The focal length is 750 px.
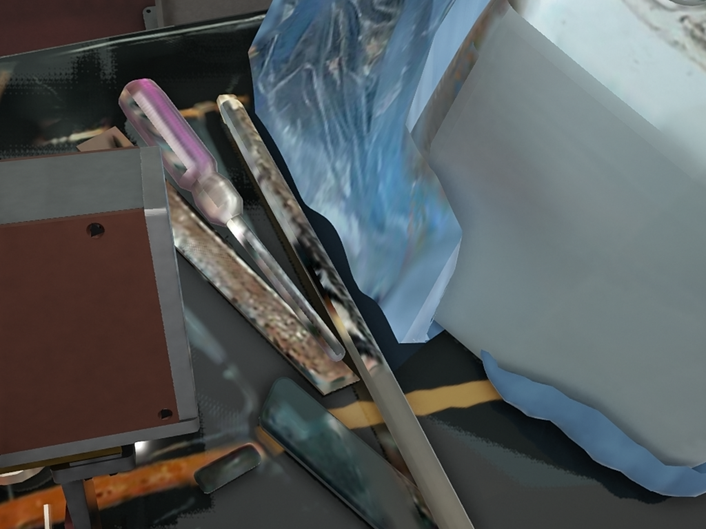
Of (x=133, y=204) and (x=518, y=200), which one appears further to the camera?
(x=518, y=200)

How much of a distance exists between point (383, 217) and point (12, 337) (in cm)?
18.5

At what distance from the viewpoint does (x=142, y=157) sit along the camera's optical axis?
0.737 feet

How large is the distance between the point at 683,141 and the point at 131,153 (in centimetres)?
17.7

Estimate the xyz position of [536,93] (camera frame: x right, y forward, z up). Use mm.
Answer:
(66, 268, 61)

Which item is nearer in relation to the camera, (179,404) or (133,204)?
(133,204)

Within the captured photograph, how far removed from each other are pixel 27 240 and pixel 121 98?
24.7 centimetres

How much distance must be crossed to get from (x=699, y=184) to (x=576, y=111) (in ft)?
0.157

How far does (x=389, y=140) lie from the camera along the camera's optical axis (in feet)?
1.134

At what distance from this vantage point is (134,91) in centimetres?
41.5

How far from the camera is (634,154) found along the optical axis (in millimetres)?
258

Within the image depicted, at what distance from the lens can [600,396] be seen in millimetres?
367

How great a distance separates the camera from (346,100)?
0.382m

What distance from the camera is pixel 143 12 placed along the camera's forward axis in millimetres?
1062

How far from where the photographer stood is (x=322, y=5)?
0.418 metres

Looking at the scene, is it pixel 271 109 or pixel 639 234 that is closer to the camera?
pixel 639 234

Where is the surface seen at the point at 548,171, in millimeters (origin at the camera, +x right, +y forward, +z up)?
(75, 287, 36)
